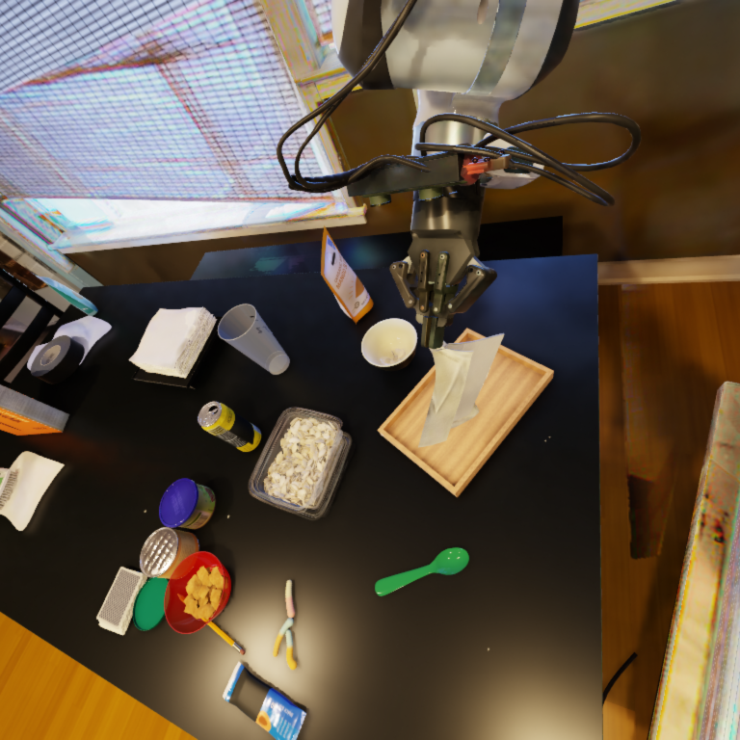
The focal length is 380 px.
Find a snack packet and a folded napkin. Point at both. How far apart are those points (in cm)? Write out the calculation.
Snack packet: pixel (269, 709), depth ≈ 55.3 cm
Folded napkin: pixel (461, 359), depth ≈ 47.5 cm
Offset across the image ≈ 56.9 cm
Depth offset = 55.3 - 47.5 = 7.8 cm
Straight-line distance = √(offset across the image² + depth offset²) = √(56.9² + 7.8²) = 57.4 cm
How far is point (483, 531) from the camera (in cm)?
58.7
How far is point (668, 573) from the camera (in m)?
1.040
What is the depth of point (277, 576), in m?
0.662
